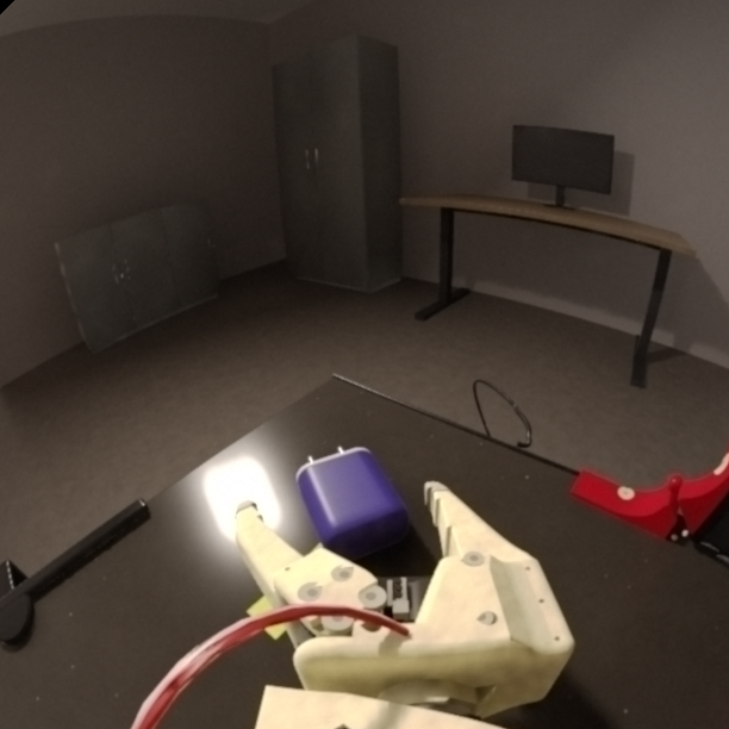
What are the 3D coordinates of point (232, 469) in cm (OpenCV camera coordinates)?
(-8.6, 6.7, 22.1)

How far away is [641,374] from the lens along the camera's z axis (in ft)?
4.88

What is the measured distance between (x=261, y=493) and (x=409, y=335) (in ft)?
6.16

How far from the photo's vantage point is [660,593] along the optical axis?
0.374ft

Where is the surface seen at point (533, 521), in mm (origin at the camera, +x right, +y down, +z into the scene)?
(90, 84, 171)

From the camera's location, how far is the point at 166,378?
180.8 cm

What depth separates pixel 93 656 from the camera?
10.4cm

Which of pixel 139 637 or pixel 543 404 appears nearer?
pixel 139 637

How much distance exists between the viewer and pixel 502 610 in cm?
6.3

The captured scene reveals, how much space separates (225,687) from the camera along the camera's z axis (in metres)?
0.10

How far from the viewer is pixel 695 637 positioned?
0.283 feet

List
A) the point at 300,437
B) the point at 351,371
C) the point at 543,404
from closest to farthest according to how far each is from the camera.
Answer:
the point at 300,437
the point at 543,404
the point at 351,371

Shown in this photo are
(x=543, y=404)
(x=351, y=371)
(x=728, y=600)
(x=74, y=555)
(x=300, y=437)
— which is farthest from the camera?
(x=351, y=371)

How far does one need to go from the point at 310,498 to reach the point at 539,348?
1936 mm

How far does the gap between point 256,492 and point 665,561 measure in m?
0.24

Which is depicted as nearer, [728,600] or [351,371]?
[728,600]

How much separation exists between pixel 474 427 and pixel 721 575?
4.100 ft

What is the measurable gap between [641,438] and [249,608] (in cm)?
155.3

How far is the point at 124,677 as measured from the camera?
0.324ft

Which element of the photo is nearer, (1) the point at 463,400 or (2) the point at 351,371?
(1) the point at 463,400

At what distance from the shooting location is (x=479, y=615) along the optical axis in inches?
2.49

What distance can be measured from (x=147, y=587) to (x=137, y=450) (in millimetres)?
1449

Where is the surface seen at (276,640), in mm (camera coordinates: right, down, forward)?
(-40, 119, 126)
